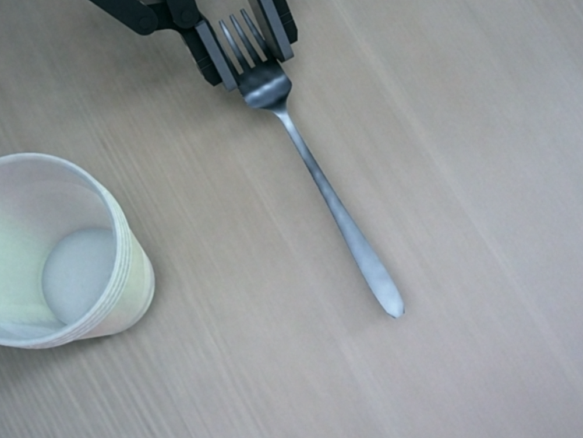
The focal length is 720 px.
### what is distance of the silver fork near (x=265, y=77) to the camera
35.9 cm or so.

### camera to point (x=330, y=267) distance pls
Maybe 37.3 cm.

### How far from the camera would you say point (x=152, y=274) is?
Looks like 36.4 cm.

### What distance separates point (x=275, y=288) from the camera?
It's about 37.2 cm away.

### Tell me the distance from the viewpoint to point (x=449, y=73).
39.1 cm from the camera.

